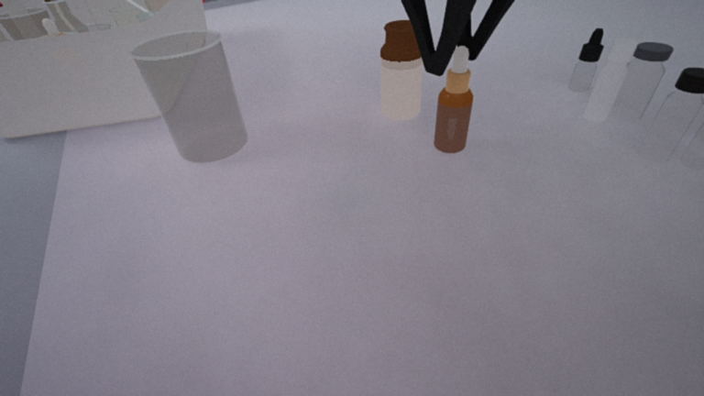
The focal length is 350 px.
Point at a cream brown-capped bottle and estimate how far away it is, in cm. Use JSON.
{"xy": [404, 92], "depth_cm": 33.5}
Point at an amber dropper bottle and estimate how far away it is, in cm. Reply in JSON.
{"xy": [455, 95], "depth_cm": 27.4}
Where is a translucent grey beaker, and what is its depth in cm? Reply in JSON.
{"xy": [197, 68], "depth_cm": 27.1}
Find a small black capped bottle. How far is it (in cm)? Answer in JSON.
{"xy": [584, 72], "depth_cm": 36.2}
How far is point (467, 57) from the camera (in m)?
0.260
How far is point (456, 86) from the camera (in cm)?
27.1
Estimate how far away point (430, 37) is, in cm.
24.0
